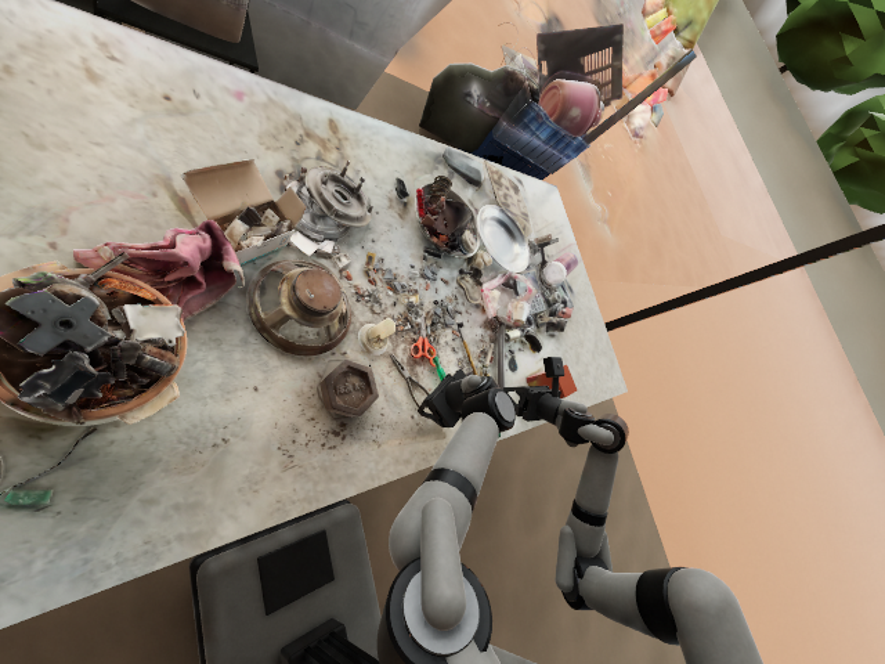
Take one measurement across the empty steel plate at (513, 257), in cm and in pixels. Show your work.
Actual size ≈ 24.7 cm
Edges: (486, 205), (520, 272)
Size in pixels = sqrt((520 - 486)^2 + (272 - 205)^2) = 75 px
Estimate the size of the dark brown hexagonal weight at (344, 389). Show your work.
Actual size ≈ 10.6 cm
Edges: (322, 395), (376, 382)
Size in pixels = sqrt((376 - 322)^2 + (395 - 382)^2) = 56 px
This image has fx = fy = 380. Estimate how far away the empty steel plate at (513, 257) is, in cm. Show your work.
Depth = focal length * actual size / size in pixels = 380 * 24.7 / 75 = 125.1 cm
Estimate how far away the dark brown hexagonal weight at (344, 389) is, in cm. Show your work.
Depth = focal length * actual size / size in pixels = 380 * 10.6 / 56 = 71.9 cm
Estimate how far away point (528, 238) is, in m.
1.40
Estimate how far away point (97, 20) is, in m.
0.69
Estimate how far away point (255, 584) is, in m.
1.03
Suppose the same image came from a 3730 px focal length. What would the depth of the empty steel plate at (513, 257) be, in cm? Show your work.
Depth = focal length * actual size / size in pixels = 3730 * 24.7 / 75 = 1228.4 cm
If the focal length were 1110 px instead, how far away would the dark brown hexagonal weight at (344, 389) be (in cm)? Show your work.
Depth = focal length * actual size / size in pixels = 1110 * 10.6 / 56 = 210.1 cm
